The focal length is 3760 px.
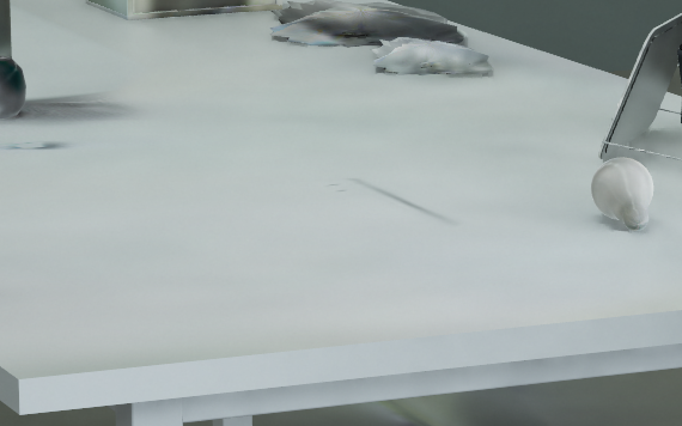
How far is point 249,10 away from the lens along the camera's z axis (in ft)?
17.94

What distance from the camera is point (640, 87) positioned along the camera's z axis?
4272 mm

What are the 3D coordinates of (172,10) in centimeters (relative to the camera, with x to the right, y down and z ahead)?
(-24.3, -29.3, 542.9)

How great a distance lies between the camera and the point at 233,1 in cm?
546.2

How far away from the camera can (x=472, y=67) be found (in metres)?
4.87

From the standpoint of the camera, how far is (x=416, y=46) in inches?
194.47

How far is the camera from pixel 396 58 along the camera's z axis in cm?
492.1

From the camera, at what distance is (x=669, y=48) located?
14.198ft

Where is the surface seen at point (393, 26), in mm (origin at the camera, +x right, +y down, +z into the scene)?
(71, -255, 5158)

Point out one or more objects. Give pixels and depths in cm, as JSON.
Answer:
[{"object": "thin rectangular slab", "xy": [657, 43], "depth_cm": 424.5}, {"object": "white light bulb", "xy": [616, 176], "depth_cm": 389.5}]

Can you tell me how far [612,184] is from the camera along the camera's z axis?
12.776ft
